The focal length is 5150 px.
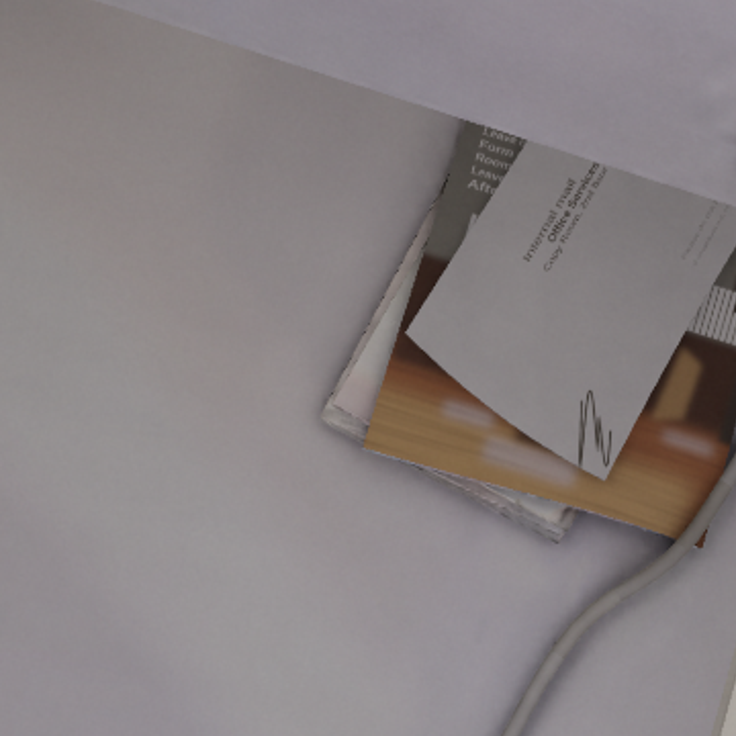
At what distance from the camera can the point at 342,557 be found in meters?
3.06

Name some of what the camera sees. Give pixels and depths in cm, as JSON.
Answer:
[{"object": "magazine", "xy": [714, 352], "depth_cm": 309.2}, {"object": "envelope", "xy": [604, 262], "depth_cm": 310.3}, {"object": "booklet", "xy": [354, 426], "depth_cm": 307.5}]

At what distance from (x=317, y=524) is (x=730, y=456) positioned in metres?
0.25

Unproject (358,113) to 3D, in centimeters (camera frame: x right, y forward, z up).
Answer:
(-0.6, 315.9, 15.6)

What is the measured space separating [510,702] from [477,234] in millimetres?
287

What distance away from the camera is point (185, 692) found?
302.1 cm

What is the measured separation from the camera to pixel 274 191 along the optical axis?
10.293ft

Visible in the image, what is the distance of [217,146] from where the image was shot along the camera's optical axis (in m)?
3.15

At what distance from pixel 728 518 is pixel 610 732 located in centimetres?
15.4

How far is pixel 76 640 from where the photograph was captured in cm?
302.8

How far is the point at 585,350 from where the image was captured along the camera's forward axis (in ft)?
10.12

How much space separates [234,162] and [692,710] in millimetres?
438

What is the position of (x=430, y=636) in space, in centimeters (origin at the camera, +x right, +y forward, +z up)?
(3.7, 304.3, -15.9)

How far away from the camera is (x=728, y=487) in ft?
10.05

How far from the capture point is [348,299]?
3115mm
